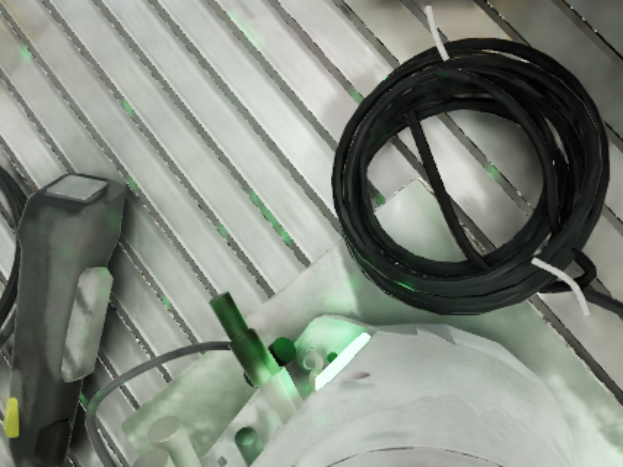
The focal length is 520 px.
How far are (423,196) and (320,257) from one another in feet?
0.230

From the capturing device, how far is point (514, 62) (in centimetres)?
26.2

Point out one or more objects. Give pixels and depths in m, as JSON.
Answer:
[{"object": "dark grey handheld controller", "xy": [66, 263], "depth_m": 0.315}]

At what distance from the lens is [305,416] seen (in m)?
0.196

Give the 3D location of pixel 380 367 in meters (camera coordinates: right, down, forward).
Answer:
(0.028, 0.054, 0.210)

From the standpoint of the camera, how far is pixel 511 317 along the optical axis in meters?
0.284

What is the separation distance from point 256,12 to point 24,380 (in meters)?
0.277

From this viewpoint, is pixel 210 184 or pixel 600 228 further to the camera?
pixel 210 184

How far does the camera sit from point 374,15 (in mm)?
320

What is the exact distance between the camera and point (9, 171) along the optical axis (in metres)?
0.372

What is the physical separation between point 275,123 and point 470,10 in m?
0.135

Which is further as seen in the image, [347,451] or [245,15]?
[245,15]

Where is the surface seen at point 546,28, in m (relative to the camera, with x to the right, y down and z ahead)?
(0.135, -0.118, 0.298)

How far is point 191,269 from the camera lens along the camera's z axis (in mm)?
339

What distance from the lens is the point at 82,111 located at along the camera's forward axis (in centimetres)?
36.1

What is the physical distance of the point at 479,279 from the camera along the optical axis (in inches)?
10.14

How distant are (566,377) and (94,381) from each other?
29.3 cm
